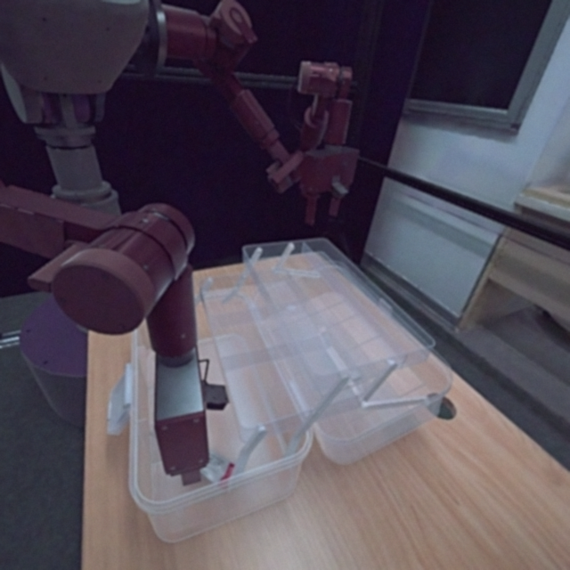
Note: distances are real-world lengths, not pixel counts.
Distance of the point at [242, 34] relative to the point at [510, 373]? 1.64 m.
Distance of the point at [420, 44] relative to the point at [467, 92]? 0.38 m.
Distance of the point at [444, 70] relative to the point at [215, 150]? 1.14 m.
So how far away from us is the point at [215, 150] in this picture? 1.63 m.
